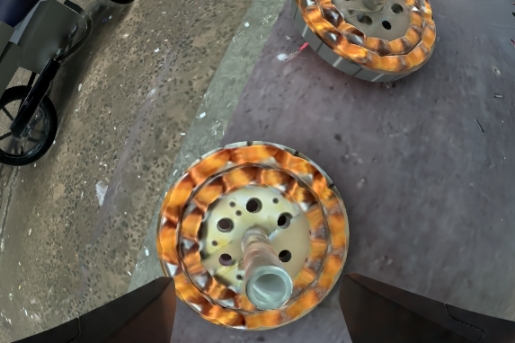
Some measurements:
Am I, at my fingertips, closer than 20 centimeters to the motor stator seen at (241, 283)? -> Yes.
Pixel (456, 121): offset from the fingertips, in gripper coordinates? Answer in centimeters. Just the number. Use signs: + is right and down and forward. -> [17.0, -7.3, 9.4]
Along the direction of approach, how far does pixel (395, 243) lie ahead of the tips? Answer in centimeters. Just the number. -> 8.7
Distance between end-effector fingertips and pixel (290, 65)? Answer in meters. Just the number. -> 0.192
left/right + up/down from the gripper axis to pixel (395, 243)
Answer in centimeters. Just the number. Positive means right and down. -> [10.9, 2.2]
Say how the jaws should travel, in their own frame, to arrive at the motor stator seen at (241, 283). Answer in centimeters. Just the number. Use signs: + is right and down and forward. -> [-0.3, 4.1, 7.9]
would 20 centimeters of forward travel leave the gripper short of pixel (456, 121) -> No.
